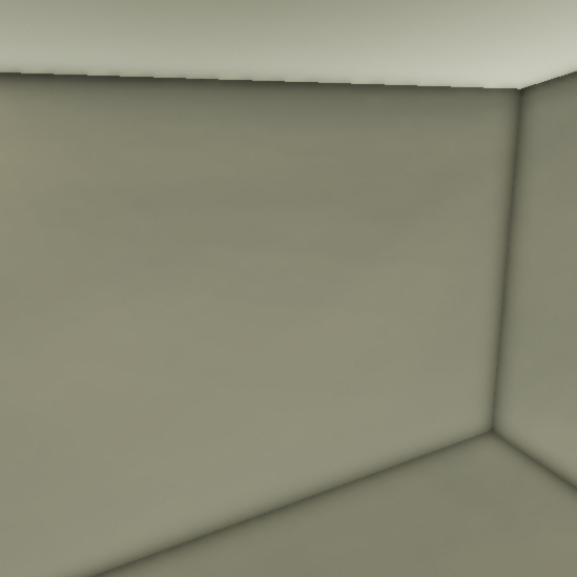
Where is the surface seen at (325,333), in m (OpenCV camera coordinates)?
(0.027, 0.033, 0.268)

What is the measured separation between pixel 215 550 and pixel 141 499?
0.212 feet

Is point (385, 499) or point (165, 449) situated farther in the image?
point (385, 499)

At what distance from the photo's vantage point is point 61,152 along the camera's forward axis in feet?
0.640

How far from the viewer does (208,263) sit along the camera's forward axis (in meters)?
0.230

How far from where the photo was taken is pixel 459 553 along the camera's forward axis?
0.773ft

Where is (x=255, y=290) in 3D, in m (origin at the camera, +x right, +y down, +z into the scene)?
(-0.021, 0.002, 0.244)

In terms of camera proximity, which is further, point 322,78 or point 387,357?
point 387,357

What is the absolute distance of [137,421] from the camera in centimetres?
23.5

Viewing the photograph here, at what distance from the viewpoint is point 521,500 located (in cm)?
27.0

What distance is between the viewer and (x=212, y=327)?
23.9 centimetres

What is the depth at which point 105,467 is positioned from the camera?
235mm

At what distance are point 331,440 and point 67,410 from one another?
7.31 inches

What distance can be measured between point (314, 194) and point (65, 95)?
142mm

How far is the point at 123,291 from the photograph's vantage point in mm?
218

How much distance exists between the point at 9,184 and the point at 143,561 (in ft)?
0.827

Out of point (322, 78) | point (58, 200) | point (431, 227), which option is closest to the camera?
point (58, 200)

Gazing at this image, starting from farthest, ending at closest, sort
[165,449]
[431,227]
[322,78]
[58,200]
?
[431,227]
[165,449]
[322,78]
[58,200]

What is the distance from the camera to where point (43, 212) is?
19.8cm

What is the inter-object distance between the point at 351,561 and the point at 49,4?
318 mm

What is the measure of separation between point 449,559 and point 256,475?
141 millimetres

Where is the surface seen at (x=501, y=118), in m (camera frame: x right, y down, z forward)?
(0.161, -0.128, 0.280)

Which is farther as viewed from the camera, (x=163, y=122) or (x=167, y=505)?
(x=167, y=505)
